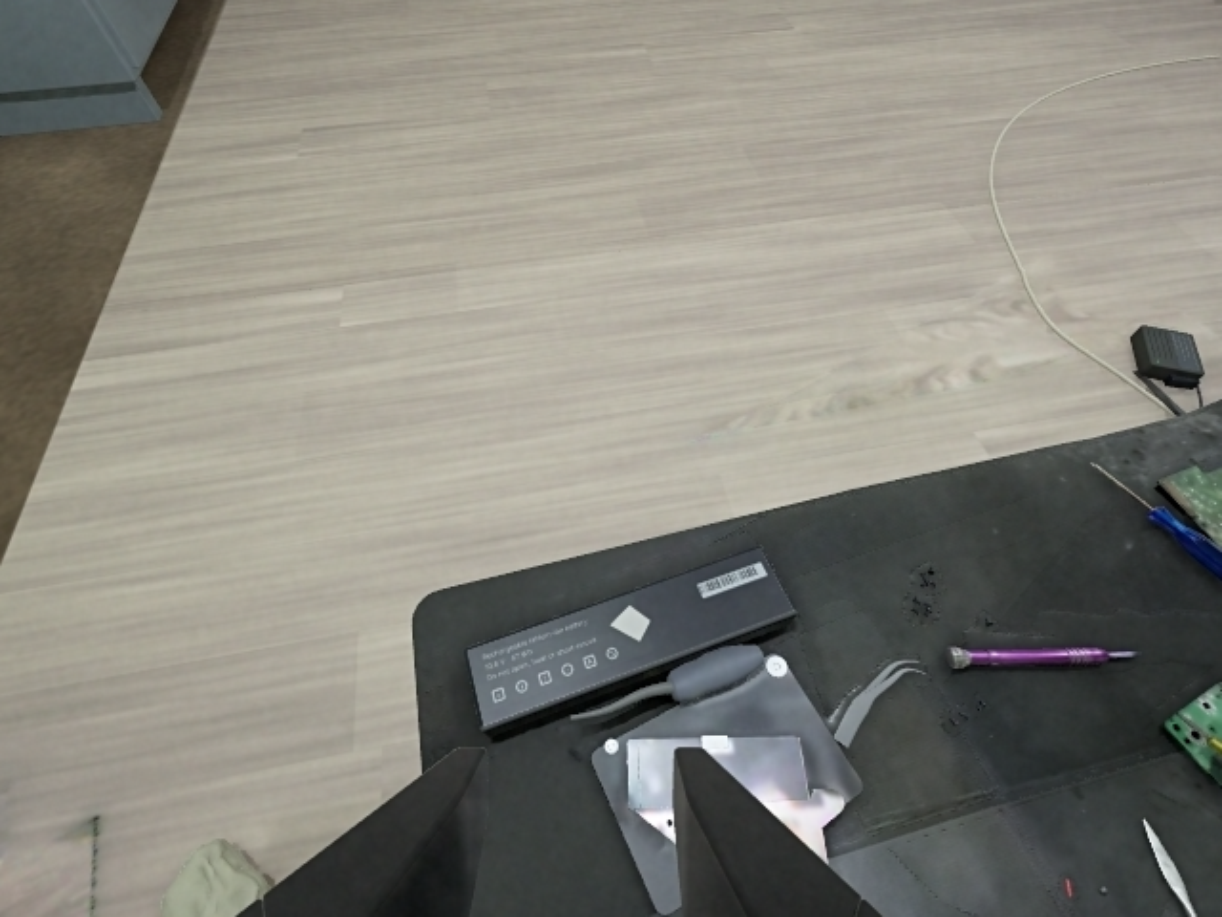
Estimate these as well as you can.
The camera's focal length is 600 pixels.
[request] How far does the black laptop battery extend at its longest? Tell me briefly.
[reply] 204 mm or so.
[request] Taking depth into account, what's the distance between the blue handled screwdriver at [1180, 533] and the black power adapter at [1156, 362]? Tell me briefly.
[reply] Straight line: 627 mm.
[request] Which is closest to the camera between the black power adapter at [1156, 362] and the blue handled screwdriver at [1180, 533]? Answer in a sentence.
[reply] It's the blue handled screwdriver.
[request] Kindly provide the distance between the grey curved tweezers at [873, 690] and the black laptop battery at [674, 614]. Answer in a sentence.
[reply] That's roughly 129 mm.
[request] how wide would u say the black laptop battery is
Tell me briefly.
[reply] Maybe 54 mm.
